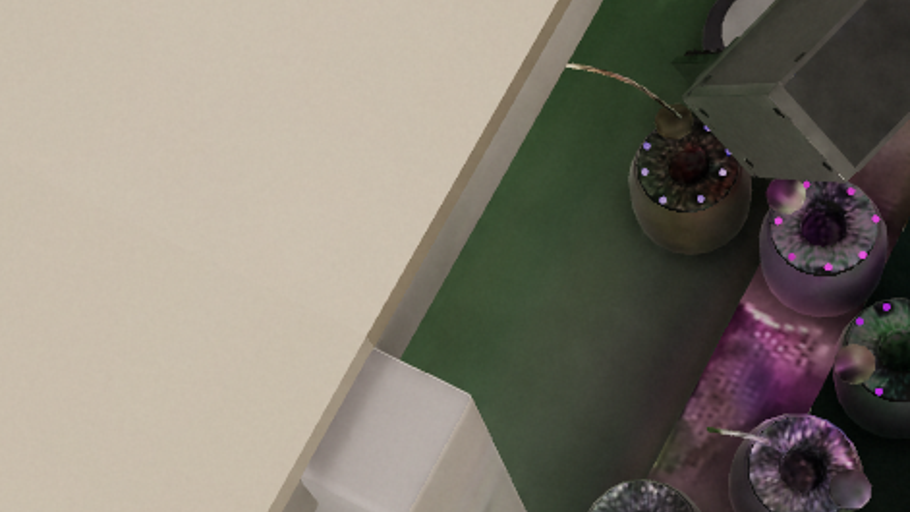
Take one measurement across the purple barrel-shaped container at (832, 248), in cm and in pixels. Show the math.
Real size ≈ 5.1 cm
Edges: (759, 248), (886, 248)
Size in pixels = 886 - 759 = 127 px
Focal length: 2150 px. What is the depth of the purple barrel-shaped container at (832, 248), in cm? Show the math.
Distance from the camera = focal length × real size / size in pixels = 2150 × 5.1 / 127 = 86.3 cm
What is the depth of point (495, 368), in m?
0.943
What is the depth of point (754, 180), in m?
0.946
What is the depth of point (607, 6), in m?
0.989
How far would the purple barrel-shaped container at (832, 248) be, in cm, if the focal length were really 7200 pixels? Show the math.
Distance from the camera = focal length × real size / size in pixels = 7200 × 5.1 / 127 = 289.1 cm
